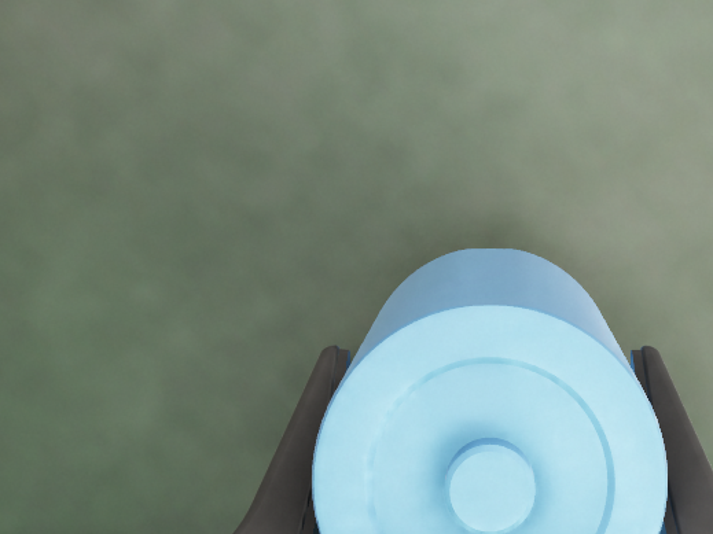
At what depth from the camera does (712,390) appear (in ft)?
0.699

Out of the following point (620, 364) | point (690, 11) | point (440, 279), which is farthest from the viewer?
point (690, 11)

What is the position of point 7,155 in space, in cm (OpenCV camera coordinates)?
(-5.0, -1.6, 22.1)

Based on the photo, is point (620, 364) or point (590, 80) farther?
point (590, 80)

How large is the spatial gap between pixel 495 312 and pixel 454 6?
0.083 meters

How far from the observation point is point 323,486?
13.8cm

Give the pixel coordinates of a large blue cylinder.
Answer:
(524, 519)

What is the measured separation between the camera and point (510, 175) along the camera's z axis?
0.211 meters

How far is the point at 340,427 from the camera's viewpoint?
137 millimetres

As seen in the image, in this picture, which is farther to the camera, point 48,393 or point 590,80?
point 48,393

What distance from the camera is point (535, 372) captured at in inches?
5.34

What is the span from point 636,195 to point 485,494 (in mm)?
86

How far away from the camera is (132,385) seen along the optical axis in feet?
0.738

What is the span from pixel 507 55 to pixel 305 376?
5.5cm

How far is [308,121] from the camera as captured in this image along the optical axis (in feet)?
0.700

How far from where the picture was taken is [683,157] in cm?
20.7

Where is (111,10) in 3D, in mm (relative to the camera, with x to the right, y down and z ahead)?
(-35, -36, 214)

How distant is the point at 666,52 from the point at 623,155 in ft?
0.052
